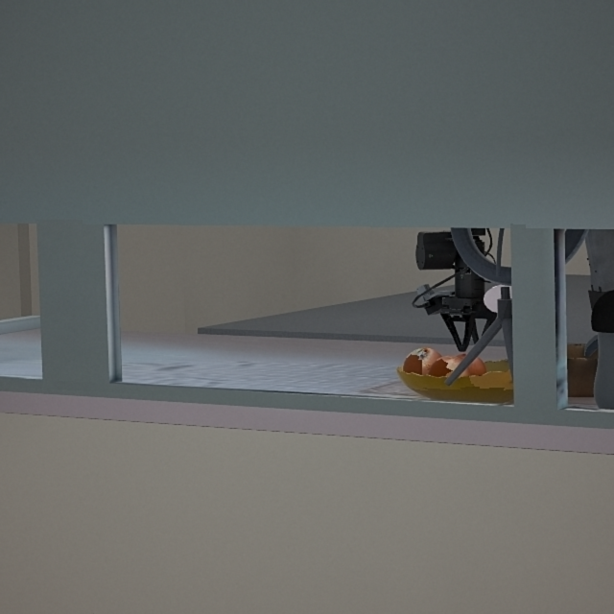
the point at <417, 289> depth (meters) = 4.45
depth to the point at <377, 333> (meters) = 6.42
the point at <377, 333> ↔ the point at <458, 299> distance (meters) = 2.05
the point at <458, 299> camera depth (meters) = 4.37
range to the point at <459, 235> (meters) = 4.00
the point at <417, 289> to the point at <588, 245> dist (meters) = 0.34
